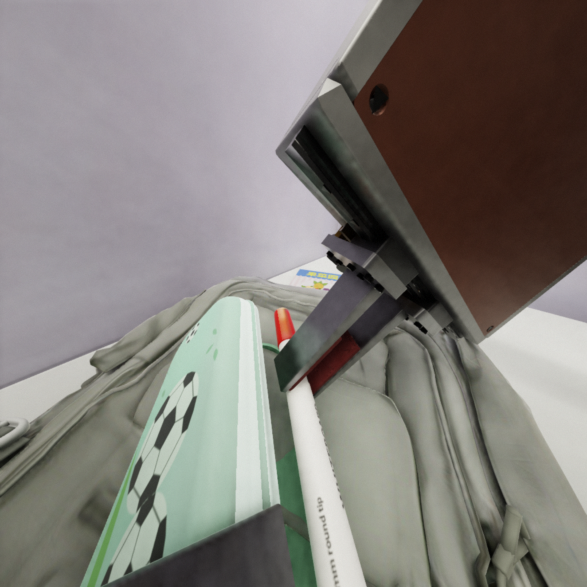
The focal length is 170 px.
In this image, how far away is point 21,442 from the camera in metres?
0.11

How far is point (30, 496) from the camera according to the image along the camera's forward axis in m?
0.10

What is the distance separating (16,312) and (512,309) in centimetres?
41.7

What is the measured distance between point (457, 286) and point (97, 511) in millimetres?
227

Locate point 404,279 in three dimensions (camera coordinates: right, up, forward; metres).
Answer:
(0.043, 0.005, 0.066)

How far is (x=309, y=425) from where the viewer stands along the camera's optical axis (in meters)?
0.08

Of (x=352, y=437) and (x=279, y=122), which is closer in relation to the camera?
(x=352, y=437)

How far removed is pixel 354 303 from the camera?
0.08m

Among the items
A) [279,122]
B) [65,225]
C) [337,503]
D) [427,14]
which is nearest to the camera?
[427,14]

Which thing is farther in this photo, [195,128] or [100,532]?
[195,128]

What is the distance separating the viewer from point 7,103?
0.14 meters

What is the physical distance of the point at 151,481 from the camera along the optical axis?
0.06m

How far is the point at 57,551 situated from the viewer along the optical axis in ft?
0.29

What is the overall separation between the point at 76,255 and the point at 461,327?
0.36m

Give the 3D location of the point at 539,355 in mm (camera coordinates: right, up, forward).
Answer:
(371, -93, 257)

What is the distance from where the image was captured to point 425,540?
9.1 centimetres

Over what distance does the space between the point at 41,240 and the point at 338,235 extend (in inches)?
11.43
